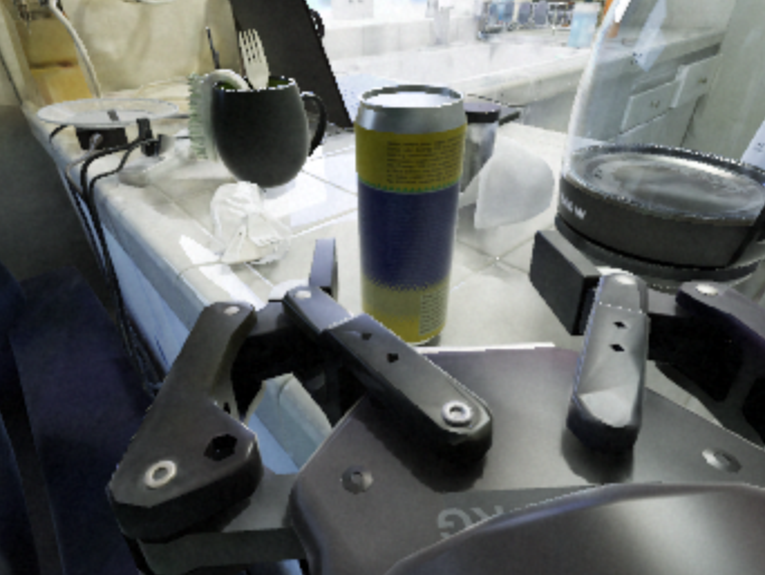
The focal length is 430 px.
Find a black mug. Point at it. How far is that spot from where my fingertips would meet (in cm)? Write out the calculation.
Where the fingertips would meet: pixel (431, 249), depth ≈ 17.2 cm
Black mug: pixel (276, 119), depth ≈ 43.9 cm
Ahead = object depth - fingertip depth = 43.9 - 17.2 = 26.7 cm
Right of the fingertips ≈ -11.5 cm
Down from the fingertips ≈ -13.8 cm
Straight-line distance = √(ahead² + right² + down²) = √(26.7² + (-11.5)² + (-13.8)²) = 32.2 cm
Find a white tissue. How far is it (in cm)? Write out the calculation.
Location: (506, 195)
Edges: (486, 227), (538, 154)
Apparent size = √((538 - 486)² + (227 - 154)²) = 90 px
Physical size ≈ 6.8 cm
Distance = focal length · physical size / apparent size = 430 · 6.8 / 90 = 32.5 cm
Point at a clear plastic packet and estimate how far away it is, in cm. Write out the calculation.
Location: (249, 215)
Edges: (214, 223), (288, 227)
Apparent size = √((288 - 214)² + (227 - 223)²) = 74 px
Physical size ≈ 6.7 cm
Distance = focal length · physical size / apparent size = 430 · 6.7 / 74 = 38.9 cm
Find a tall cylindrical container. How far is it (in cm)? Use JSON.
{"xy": [414, 180], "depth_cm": 20.9}
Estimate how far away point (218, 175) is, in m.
0.532
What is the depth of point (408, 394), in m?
0.078
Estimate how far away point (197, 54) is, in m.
1.076
